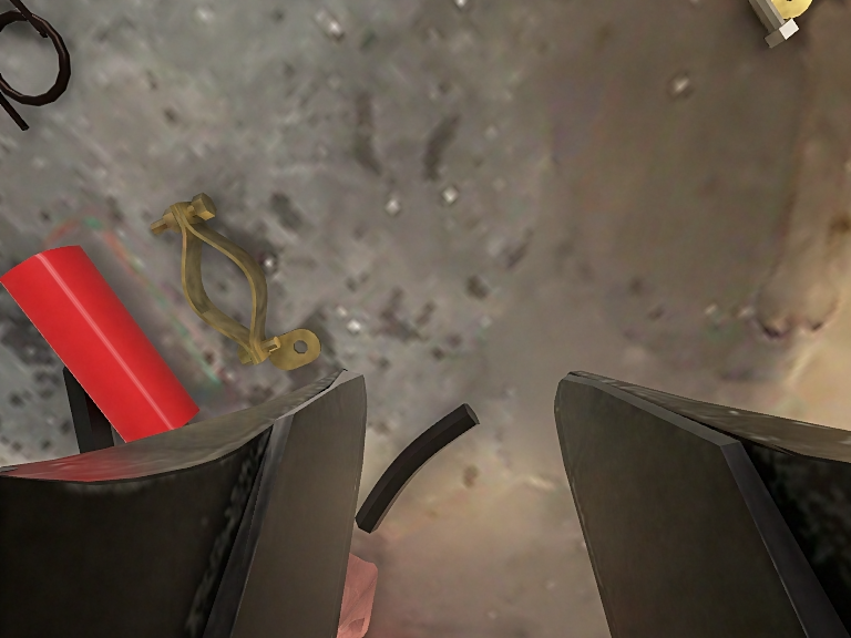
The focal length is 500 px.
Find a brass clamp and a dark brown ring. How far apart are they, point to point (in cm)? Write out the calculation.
Brass clamp: at (256, 347), depth ≈ 18.8 cm
Dark brown ring: at (58, 43), depth ≈ 17.1 cm
Difference in the image plane ≈ 12.2 cm
Depth difference = 18.8 - 17.1 = 1.7 cm
Distance = √(difference in the image plane² + depth difference²) = √(12.2² + 1.7²) = 12.3 cm
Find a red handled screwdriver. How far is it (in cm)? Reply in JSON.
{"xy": [103, 346], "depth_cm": 17.6}
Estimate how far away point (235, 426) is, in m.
0.055
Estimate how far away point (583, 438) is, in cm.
9.0
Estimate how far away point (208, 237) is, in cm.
17.8
